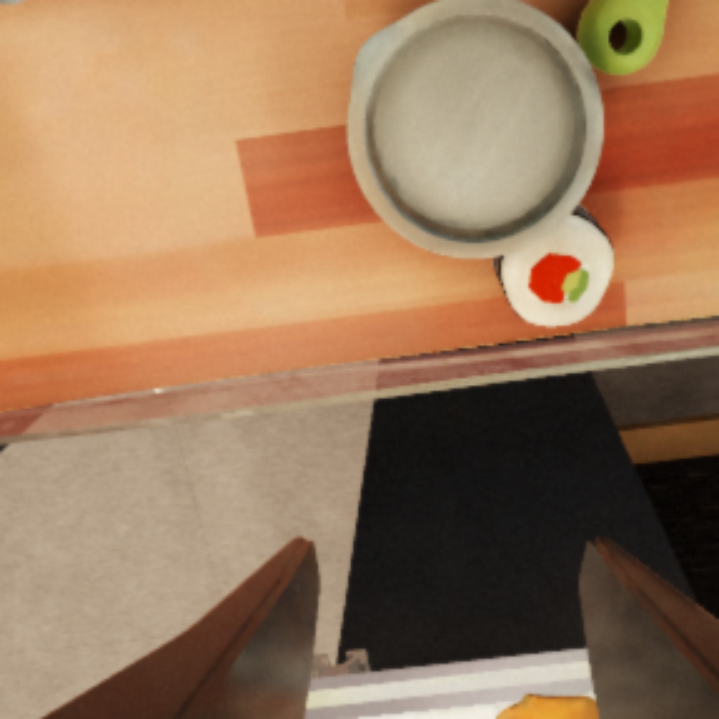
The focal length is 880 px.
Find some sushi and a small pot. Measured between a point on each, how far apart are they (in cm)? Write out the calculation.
Sushi: at (559, 281), depth ≈ 25.0 cm
Small pot: at (469, 83), depth ≈ 23.5 cm
Gap across the image ≈ 5.8 cm
Depth gap = 25.0 − 23.5 = 1.5 cm
Straight-line distance = √(gap across the image² + depth gap²) = √(5.8² + 1.5²) = 6.0 cm
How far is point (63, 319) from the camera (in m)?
0.286
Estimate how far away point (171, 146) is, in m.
0.266
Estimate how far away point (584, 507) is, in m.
0.413
